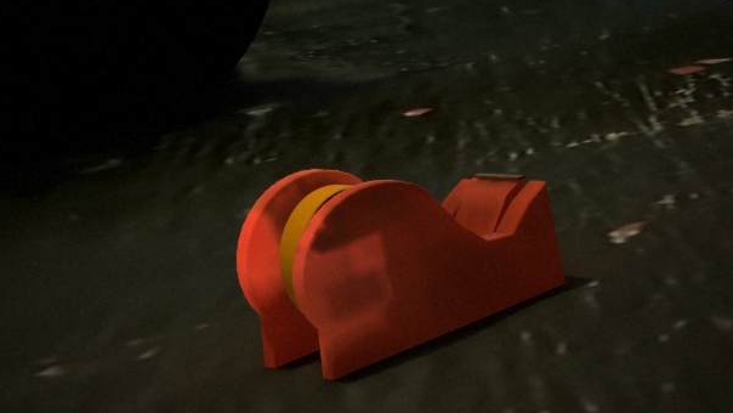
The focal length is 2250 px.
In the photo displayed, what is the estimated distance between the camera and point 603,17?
1.15m

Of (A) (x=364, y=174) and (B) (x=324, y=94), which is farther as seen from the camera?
(B) (x=324, y=94)

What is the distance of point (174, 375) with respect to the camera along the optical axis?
649 mm

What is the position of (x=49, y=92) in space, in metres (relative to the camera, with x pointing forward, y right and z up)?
(1.072, -0.151, 0.054)

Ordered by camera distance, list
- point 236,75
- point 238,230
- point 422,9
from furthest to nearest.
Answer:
1. point 422,9
2. point 236,75
3. point 238,230

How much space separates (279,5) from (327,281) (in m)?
0.88

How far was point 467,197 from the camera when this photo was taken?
0.67m

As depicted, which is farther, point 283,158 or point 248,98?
point 248,98

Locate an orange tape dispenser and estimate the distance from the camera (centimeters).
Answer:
(379,273), 62.0 centimeters

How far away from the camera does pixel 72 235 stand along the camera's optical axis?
0.88 meters

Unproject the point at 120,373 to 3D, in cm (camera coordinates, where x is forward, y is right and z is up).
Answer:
(66.3, -7.2, -4.9)

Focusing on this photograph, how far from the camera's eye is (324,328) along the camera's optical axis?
0.61m

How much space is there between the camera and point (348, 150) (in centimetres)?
93.4

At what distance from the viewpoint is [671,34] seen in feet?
3.47

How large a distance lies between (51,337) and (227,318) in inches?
2.44

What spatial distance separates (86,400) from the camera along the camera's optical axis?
64.3 cm

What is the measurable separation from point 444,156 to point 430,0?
0.47 m

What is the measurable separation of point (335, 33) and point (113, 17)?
0.793 ft
